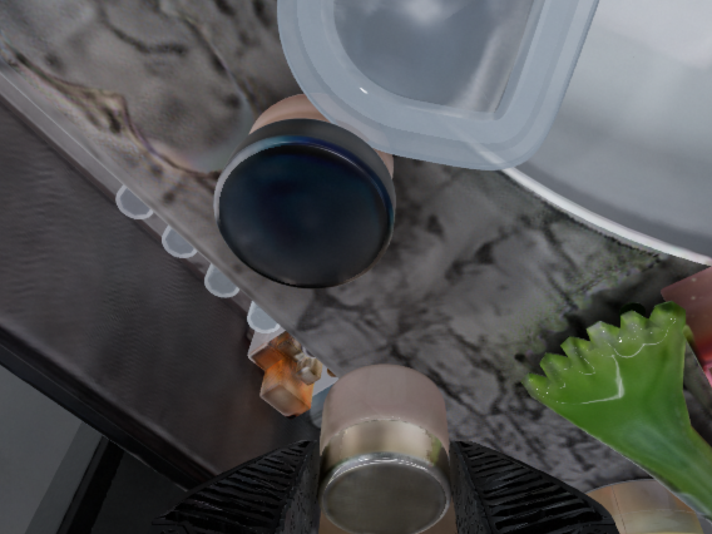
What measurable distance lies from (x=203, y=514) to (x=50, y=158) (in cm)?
56.4

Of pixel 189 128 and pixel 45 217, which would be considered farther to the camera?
pixel 45 217

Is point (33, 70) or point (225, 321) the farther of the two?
point (225, 321)

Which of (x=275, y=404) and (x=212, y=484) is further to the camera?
(x=275, y=404)

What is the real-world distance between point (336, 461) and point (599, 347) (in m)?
0.10

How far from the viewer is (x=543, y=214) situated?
0.20 metres

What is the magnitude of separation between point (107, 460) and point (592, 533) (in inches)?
24.98

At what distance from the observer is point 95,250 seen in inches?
23.88

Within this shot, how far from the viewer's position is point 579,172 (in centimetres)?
23.3

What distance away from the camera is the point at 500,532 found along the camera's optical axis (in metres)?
0.13

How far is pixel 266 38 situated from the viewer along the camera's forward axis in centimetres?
17.8

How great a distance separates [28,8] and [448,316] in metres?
0.15

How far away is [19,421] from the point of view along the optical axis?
4.228 ft

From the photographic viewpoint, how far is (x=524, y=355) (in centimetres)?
23.9

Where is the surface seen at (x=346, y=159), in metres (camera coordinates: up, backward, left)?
(0.026, -0.157, 0.002)

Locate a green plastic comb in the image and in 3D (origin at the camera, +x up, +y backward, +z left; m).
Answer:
(624, 381), at (-0.038, -0.215, -0.089)

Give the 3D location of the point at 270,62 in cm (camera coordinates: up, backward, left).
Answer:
(5.6, -18.2, 2.3)

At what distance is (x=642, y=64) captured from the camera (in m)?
0.29

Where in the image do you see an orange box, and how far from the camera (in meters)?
(295, 395), 0.651 meters

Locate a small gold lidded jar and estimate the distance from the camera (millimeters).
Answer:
(399, 400), 173 millimeters
